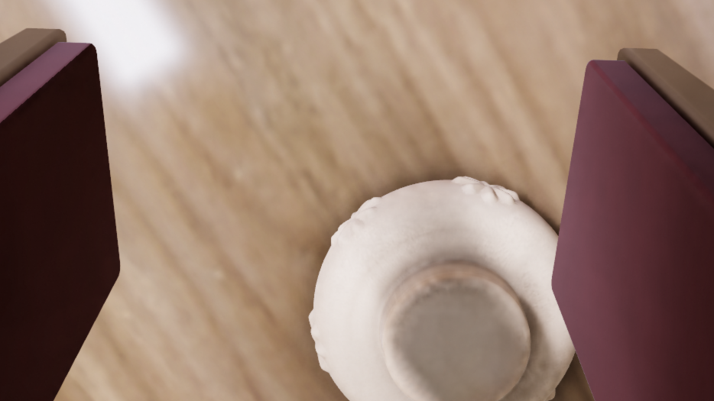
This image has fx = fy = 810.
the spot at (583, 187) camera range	7 cm
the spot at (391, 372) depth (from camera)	14 cm
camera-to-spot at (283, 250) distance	16 cm
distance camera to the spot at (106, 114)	16 cm
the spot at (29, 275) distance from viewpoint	6 cm
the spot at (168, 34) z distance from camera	16 cm
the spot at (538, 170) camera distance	16 cm
